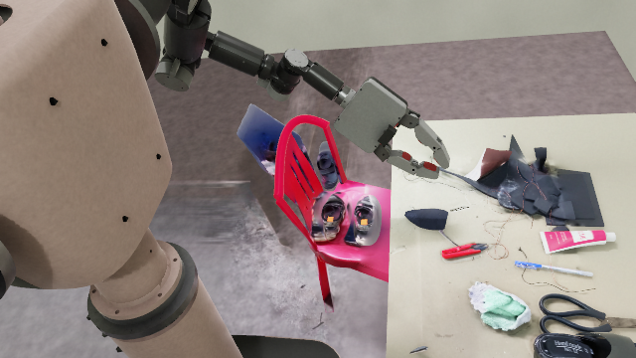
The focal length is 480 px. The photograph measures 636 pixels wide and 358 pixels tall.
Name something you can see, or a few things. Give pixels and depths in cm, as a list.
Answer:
- red chair (371,262): 142.0 cm
- black handled scissors (611,324): 92.8 cm

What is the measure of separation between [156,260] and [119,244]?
0.509ft

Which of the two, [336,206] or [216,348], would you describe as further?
[336,206]

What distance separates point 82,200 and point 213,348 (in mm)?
429

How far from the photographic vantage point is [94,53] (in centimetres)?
48.3

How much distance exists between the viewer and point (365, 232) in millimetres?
1423

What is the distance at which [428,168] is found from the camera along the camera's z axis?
110.7 cm

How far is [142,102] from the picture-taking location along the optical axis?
1.878ft

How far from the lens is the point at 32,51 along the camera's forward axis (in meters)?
0.406

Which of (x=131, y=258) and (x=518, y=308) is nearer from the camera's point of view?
(x=131, y=258)

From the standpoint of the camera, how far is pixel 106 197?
50.2 centimetres

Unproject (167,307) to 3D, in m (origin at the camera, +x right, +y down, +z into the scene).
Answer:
(-0.217, 0.185, 0.695)

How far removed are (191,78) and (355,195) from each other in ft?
2.494

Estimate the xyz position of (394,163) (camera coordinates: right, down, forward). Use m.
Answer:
(0.177, -0.036, 1.122)

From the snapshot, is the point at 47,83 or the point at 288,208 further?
the point at 288,208

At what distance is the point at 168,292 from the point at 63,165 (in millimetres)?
302

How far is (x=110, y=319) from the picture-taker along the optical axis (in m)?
0.683

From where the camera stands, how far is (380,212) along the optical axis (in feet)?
4.963
